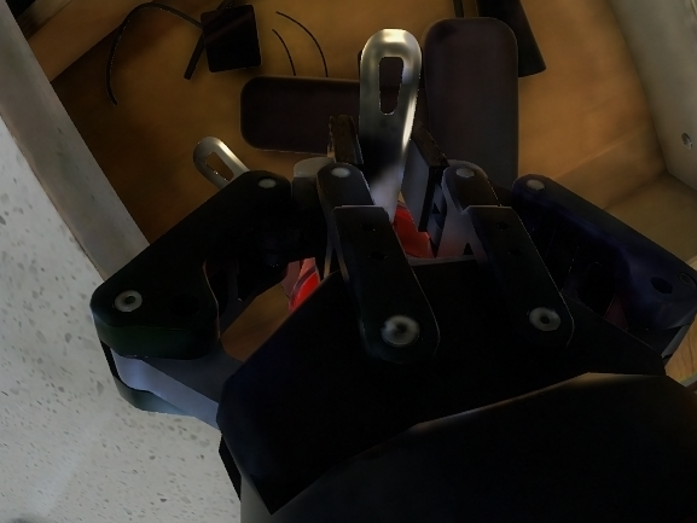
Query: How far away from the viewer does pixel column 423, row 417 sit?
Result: It's 0.073 meters away.
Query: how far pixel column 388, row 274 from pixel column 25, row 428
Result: Best guess: 0.208 meters.
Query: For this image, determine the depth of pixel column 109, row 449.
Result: The camera is 0.198 meters from pixel column 109, row 449.
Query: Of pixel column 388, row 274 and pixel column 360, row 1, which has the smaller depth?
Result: Closer: pixel column 388, row 274
